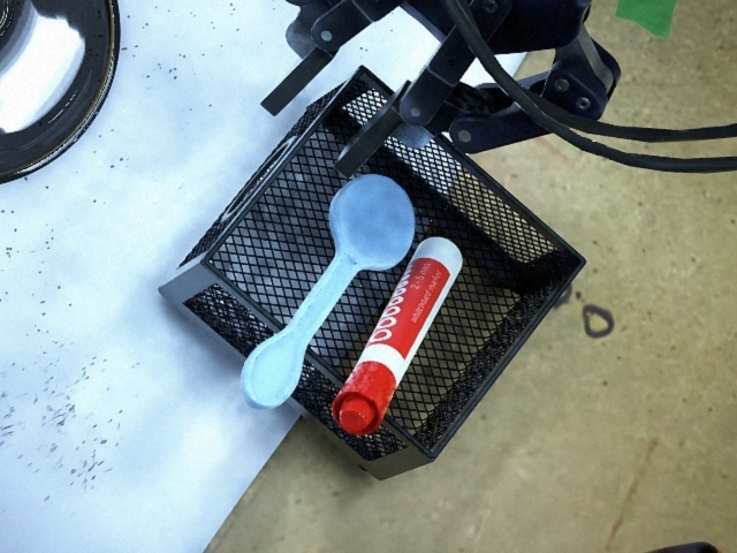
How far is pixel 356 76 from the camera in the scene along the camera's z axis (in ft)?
4.172

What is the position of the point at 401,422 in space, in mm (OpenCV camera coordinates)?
(12, 55, 1325)

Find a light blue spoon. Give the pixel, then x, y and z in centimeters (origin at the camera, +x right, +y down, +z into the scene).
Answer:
[364,217], at (-0.2, -2.2, 131.5)

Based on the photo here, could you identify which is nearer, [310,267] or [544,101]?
[544,101]

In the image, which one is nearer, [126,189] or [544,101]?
[544,101]

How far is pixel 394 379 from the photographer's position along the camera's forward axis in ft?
4.080

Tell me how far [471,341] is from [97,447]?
15.4 centimetres

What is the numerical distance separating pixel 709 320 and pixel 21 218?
276 mm

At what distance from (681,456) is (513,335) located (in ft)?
0.338

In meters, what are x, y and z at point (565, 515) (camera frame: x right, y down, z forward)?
(0.075, 0.091, 1.339)

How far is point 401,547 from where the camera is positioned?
4.321 feet

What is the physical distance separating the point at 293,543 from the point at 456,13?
259mm

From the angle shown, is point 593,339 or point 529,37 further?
point 593,339

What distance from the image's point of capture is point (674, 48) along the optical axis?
138.5 cm

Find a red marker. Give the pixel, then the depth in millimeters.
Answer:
[430, 281], 1294 millimeters

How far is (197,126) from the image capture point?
131.7cm

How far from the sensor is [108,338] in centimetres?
129.3

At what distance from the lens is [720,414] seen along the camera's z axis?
136.6 centimetres

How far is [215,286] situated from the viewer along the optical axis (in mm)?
1309

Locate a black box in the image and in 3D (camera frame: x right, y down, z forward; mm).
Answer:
[419, 190], at (19, -33, 1336)
